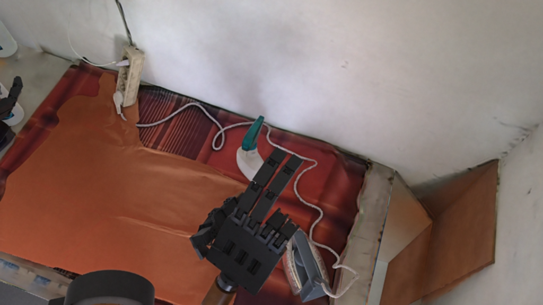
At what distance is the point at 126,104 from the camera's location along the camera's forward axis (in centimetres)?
134.6

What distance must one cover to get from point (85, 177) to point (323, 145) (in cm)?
69.2

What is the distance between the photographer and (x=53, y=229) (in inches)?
46.41

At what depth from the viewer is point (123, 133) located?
1.32 meters

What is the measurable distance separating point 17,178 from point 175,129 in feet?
1.50

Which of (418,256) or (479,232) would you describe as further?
(418,256)

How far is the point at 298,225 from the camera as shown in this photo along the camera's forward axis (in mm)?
843

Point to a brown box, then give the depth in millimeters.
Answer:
(432, 263), 1361 millimeters

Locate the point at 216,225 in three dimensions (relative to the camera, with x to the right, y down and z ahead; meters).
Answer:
(-0.112, 0.148, 0.897)

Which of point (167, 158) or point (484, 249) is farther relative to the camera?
point (167, 158)

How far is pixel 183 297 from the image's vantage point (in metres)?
1.11

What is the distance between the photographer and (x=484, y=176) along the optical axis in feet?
3.80

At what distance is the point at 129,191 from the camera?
1.24 meters

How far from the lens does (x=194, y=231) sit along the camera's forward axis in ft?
3.90

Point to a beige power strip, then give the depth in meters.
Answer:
(127, 93), 1.312 meters

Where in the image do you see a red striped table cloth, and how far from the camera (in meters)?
[341,167], 1.289 meters

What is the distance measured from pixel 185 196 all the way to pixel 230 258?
42.2cm

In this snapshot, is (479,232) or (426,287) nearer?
(479,232)

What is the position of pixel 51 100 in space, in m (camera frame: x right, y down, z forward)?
(-0.683, -0.161, 1.372)

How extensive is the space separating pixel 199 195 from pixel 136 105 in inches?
14.43

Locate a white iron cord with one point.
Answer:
(338, 261)
